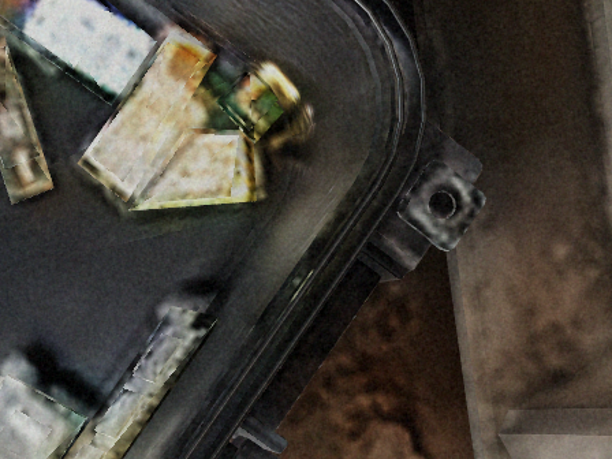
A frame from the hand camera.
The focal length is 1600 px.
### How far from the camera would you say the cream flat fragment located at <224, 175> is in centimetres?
47.3 cm

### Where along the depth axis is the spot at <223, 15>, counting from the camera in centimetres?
45.3 cm

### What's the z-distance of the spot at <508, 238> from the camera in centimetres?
46.4 cm

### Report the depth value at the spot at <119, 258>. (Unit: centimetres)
46.7 cm

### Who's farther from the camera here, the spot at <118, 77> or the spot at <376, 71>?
the spot at <118, 77>

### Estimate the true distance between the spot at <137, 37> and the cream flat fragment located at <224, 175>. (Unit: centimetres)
4.8 cm

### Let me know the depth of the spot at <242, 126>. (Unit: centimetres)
47.4 cm

